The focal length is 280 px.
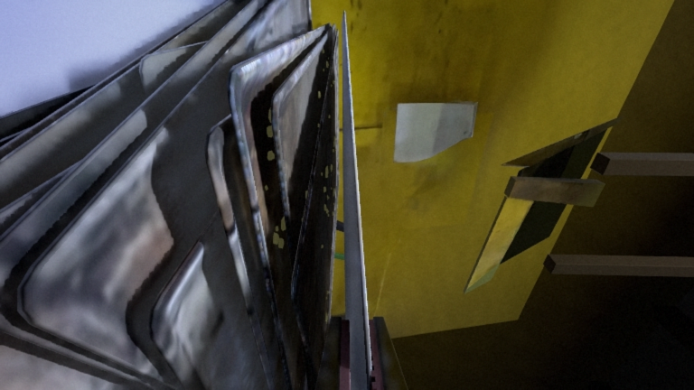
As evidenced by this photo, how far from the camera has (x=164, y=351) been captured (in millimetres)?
82

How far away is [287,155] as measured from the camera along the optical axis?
0.149 meters

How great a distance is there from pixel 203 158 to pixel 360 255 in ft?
0.258

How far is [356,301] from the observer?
102 millimetres

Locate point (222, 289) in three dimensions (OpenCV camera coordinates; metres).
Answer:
(-0.056, 0.043, 0.126)

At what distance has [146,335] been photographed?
86 millimetres

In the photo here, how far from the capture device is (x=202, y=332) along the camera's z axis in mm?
110

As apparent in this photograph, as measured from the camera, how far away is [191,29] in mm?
150

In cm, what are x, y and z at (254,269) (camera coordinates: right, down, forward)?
(-4.5, 3.6, 13.5)

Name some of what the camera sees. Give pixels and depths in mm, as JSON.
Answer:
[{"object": "stained baking tray", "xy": [310, 261], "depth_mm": 208}]

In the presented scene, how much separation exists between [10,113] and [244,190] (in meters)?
0.074

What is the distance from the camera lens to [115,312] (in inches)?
2.94

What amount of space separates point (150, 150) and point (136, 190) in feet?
0.041

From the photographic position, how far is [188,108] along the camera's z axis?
101 mm

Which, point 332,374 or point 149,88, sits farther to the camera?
point 149,88

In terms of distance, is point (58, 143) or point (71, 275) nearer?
point (71, 275)

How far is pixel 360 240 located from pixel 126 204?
0.078 meters

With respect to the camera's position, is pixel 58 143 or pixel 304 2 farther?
pixel 304 2
